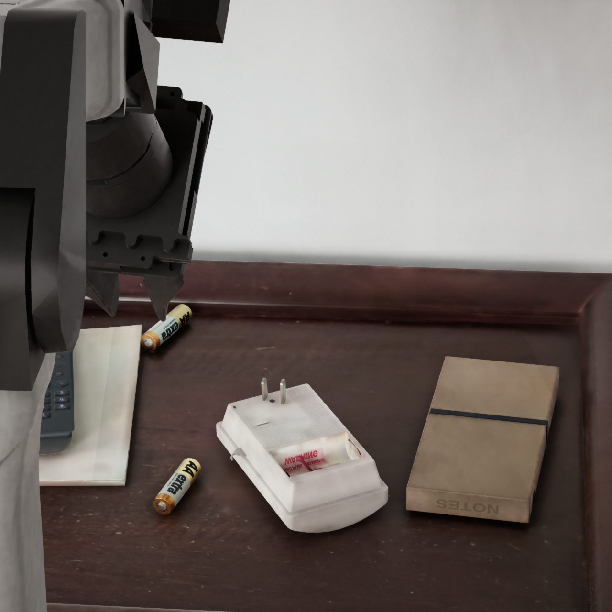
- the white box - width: 7 cm.
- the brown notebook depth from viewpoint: 157 cm.
